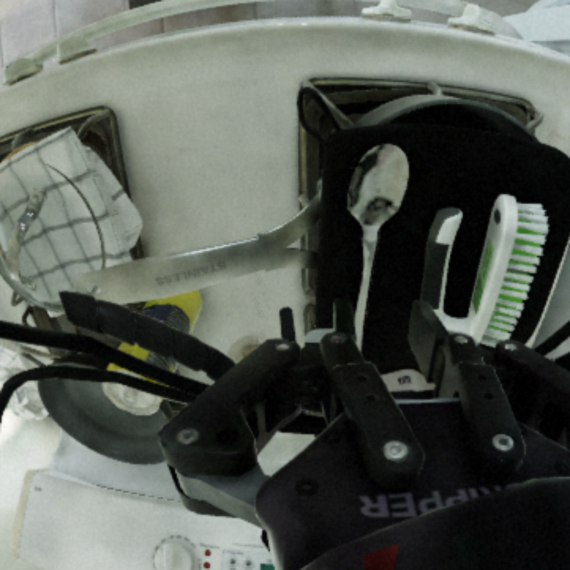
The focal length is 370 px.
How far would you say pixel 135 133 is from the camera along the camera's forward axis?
313 millimetres

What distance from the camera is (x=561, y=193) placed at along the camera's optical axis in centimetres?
18.1

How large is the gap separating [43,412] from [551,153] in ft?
3.639

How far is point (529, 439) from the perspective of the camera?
73 millimetres

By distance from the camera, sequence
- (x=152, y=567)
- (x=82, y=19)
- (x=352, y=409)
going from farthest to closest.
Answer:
(x=82, y=19) → (x=152, y=567) → (x=352, y=409)

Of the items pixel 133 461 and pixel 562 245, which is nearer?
pixel 562 245

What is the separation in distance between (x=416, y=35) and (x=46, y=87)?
34.4cm

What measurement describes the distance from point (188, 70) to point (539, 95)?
319 millimetres

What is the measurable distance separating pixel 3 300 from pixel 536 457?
592 mm

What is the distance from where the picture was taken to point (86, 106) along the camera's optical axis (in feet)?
0.979

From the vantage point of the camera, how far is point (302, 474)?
0.073 m

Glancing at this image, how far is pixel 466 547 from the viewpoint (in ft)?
0.097

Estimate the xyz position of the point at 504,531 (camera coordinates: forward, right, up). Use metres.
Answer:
(0.029, 0.024, -0.027)

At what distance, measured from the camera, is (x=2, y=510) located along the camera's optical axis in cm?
60.4

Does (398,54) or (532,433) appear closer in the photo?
(532,433)

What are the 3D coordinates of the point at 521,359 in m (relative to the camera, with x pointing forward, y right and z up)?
(0.104, 0.079, -0.024)

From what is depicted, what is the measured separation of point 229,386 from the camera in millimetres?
98
